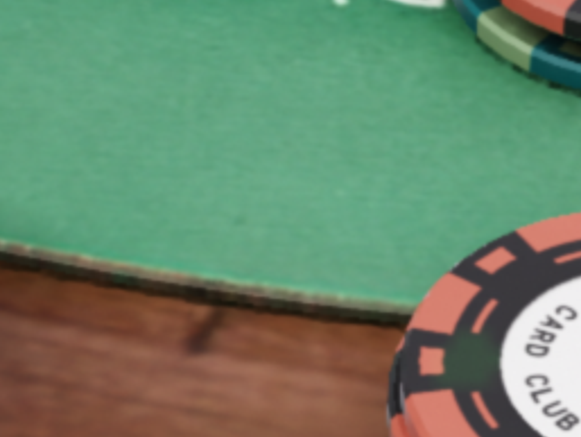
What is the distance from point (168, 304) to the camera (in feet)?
1.211

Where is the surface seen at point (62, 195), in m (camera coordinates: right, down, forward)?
(-0.021, -0.002, 0.377)

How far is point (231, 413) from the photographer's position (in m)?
0.358

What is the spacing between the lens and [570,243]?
0.327 m

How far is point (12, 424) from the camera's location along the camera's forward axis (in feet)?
1.172

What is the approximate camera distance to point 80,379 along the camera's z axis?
0.362 metres

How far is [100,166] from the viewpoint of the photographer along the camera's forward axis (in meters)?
0.380

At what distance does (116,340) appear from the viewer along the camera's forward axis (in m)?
0.365

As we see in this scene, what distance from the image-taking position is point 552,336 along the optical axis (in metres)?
0.318

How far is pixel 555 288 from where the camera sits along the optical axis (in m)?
0.323
